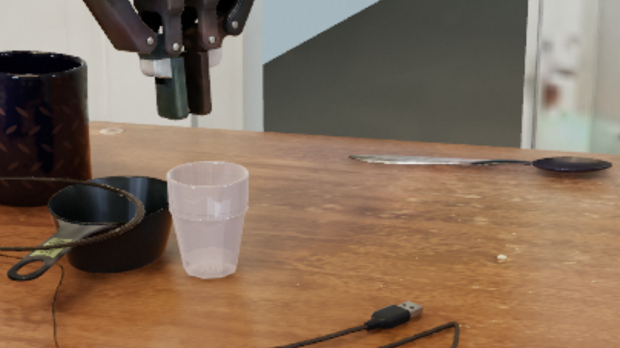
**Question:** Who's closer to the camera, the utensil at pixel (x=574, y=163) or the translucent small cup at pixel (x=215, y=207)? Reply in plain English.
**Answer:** The nearer one is the translucent small cup.

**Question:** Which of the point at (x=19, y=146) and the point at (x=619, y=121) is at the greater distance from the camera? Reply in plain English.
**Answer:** It's the point at (x=619, y=121).

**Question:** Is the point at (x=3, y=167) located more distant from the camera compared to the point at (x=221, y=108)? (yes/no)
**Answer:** no

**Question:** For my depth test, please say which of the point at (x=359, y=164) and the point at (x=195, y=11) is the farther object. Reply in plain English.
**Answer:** The point at (x=359, y=164), it's more distant.

